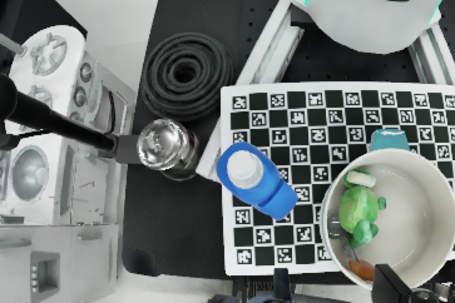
approach-axis distance from the fingertips to the shiny silver lid at (154, 147) (inches)	6.7
the blue bottle at (276, 195) distance from viewpoint (inches)	9.3
end effector to the spot at (6, 143) axial (inches)	1.0
the blue bottle at (276, 195) above/below tool axis (wrist cam) (inches)	1.2 up
the shiny silver lid at (154, 147) alignment move from the gripper's centerline (inches)	5.9 to the left / 2.6 up
